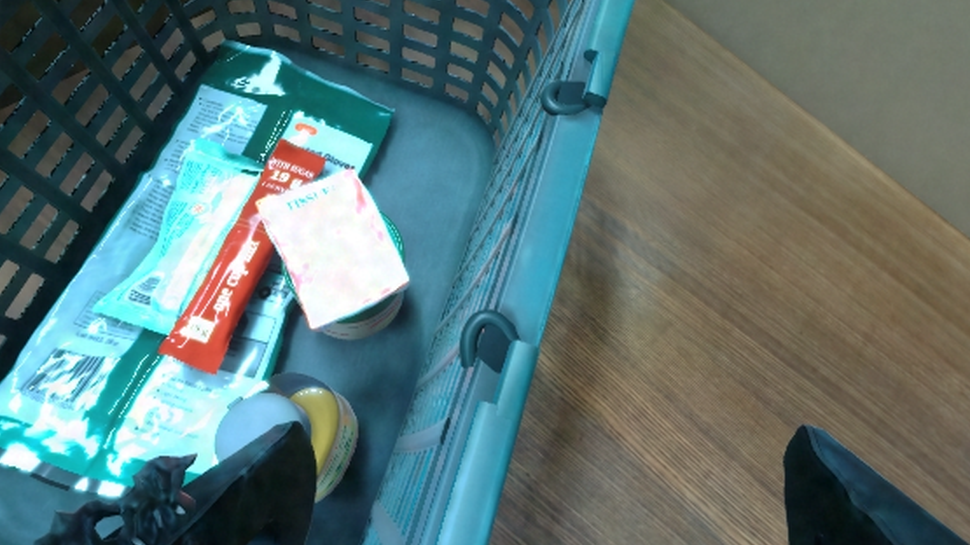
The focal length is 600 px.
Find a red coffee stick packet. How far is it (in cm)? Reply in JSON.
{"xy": [242, 250], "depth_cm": 36.5}
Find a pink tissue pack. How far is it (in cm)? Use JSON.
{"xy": [317, 240], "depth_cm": 31.1}
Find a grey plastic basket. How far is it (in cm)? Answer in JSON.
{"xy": [427, 165], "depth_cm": 46.5}
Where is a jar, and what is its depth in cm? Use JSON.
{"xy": [381, 317], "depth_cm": 37.0}
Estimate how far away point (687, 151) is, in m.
0.555
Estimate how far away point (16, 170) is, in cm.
31.5
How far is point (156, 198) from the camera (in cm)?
39.3
